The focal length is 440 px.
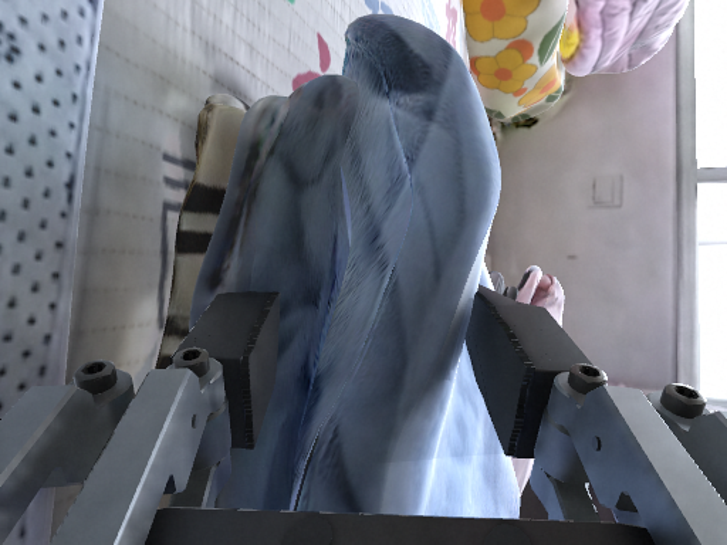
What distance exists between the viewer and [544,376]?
76 millimetres

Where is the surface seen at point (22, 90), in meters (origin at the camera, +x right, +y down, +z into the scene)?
(-0.084, -0.045, 0.107)

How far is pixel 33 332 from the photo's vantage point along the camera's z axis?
0.110 m

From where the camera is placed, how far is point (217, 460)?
0.072m

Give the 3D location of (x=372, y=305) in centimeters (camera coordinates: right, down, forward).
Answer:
(0.2, 0.8, 9.9)

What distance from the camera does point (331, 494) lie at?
0.263ft

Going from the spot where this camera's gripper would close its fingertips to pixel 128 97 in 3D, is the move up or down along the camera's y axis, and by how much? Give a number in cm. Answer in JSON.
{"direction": "up", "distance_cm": 6.0}

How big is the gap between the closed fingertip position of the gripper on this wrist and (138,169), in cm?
8.9

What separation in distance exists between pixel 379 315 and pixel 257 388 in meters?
0.029

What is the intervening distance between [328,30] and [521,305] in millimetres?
234

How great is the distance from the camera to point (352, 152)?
11.3 cm

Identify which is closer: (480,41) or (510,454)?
(510,454)

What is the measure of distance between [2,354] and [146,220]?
6.2 cm

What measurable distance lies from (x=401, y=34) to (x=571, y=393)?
0.090 m

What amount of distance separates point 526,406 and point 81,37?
0.480ft

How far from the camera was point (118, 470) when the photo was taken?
0.139 ft

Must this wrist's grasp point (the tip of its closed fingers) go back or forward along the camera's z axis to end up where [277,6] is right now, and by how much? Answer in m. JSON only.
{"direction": "forward", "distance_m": 0.085}

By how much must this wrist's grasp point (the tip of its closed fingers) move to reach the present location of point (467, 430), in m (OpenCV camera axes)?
(0.034, 0.055, 0.024)

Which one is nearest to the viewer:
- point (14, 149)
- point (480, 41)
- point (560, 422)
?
point (560, 422)

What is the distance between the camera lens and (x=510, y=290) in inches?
22.02

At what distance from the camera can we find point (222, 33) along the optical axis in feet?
0.608

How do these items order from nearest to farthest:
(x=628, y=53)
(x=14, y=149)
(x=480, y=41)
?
(x=14, y=149)
(x=480, y=41)
(x=628, y=53)

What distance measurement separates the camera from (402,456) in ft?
0.305

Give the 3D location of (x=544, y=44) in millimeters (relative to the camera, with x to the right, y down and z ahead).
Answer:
(345, -434, 831)

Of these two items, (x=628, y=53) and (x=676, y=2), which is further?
(x=628, y=53)

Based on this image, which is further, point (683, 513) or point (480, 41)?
point (480, 41)

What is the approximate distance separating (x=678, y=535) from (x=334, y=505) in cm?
5.5
